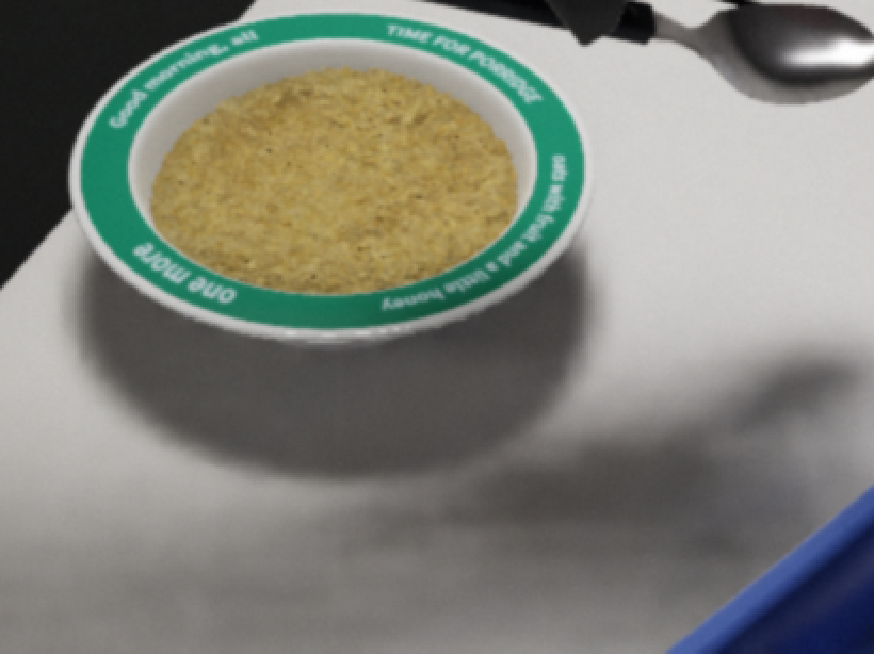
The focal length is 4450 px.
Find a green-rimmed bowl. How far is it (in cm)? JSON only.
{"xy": [158, 101], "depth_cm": 144.1}
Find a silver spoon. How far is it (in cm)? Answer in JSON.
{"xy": [783, 52], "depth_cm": 137.3}
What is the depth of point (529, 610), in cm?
133.0
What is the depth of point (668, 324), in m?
1.434
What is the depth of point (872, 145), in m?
1.509
